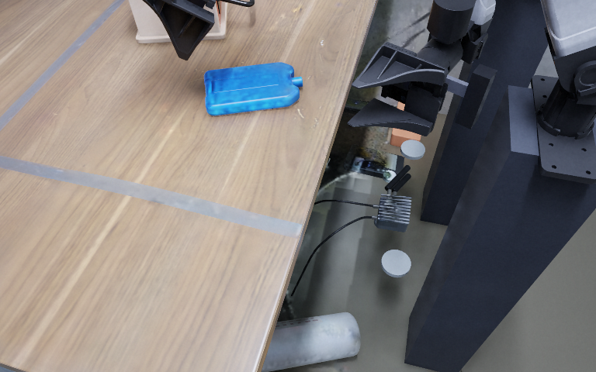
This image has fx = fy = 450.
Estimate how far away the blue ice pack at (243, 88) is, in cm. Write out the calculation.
Physical size: about 14.2 cm
Endpoints: (205, 93), (302, 82)
Apparent size = sqrt((302 - 205)^2 + (93 - 82)^2) = 98 px
Distance from the camera = focal length * physical size / apparent size = 450 * 14.2 / 98 = 65.2 cm
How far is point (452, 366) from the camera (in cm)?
119.5
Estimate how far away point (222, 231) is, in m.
0.519
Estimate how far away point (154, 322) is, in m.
0.451
